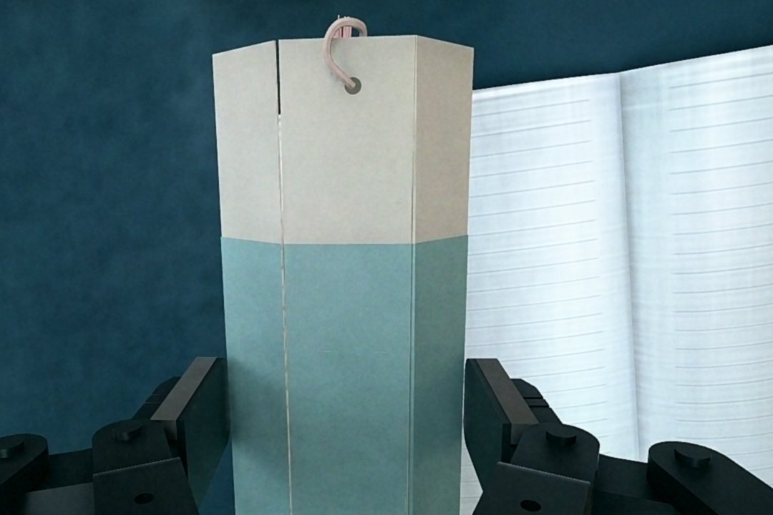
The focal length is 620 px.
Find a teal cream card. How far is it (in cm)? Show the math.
Location: (362, 380)
Opposite edges: (222, 265), (467, 265)
Size in the image = 467 - 222 = 245 px
Actual size: about 5.6 cm
Depth = focal length * actual size / size in the image = 620 * 5.6 / 245 = 14.2 cm
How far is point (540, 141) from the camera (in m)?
0.247
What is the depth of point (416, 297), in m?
0.132
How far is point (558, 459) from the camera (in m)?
0.098
